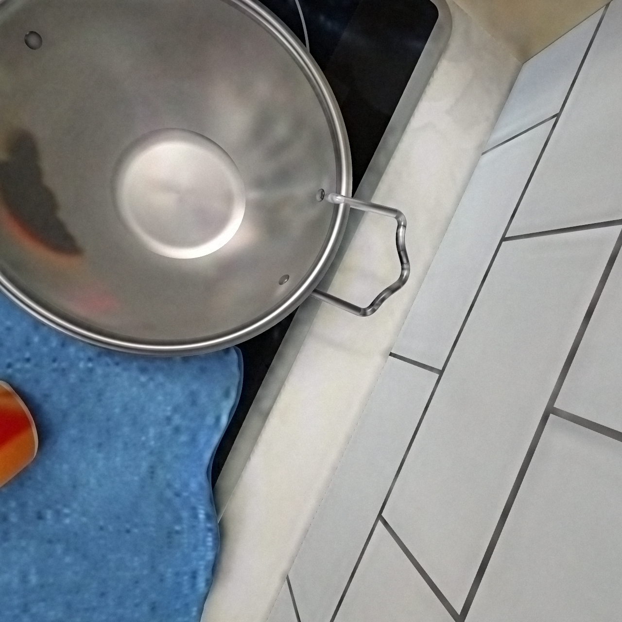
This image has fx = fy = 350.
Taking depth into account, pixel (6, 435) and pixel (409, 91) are 0.173 m apart.
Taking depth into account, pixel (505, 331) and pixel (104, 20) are 0.137 m apart.
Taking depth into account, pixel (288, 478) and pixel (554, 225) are 0.127 m apart.
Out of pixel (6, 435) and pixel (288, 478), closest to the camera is pixel (6, 435).
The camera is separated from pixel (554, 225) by 0.102 m.
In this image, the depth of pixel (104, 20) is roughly 0.093 m.
